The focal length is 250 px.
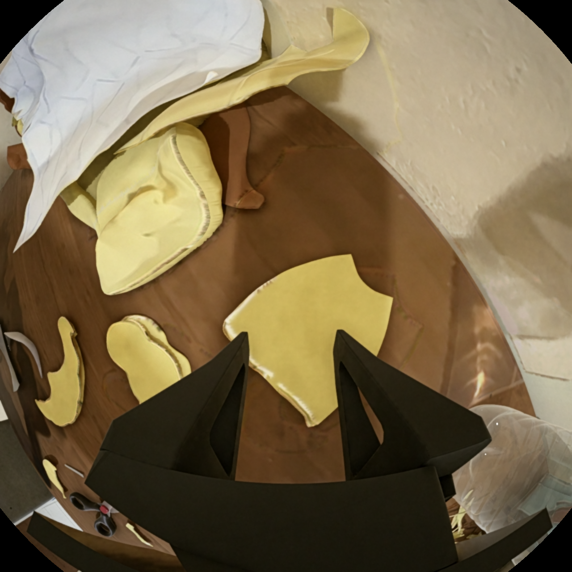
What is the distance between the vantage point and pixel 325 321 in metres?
0.163

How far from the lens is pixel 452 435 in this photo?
36mm

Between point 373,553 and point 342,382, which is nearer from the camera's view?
point 373,553

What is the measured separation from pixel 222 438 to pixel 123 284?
13.5cm

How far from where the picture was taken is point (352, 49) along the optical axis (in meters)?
0.100

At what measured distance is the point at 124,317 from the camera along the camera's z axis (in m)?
0.170

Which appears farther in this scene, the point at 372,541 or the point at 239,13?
the point at 239,13

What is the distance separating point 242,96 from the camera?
8.9 centimetres

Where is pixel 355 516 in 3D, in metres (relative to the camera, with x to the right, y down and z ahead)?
(0.012, 0.039, 0.028)

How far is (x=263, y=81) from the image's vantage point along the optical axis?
0.085 meters

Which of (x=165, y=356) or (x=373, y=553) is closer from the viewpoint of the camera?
(x=373, y=553)

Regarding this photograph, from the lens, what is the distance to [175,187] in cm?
14.7

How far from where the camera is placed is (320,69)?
0.090 metres

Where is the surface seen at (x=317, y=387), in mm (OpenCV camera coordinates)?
(21, 69, 159)

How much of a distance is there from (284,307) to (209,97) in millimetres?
137

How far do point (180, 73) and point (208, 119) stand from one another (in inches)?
2.24

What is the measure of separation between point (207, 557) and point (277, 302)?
0.487ft
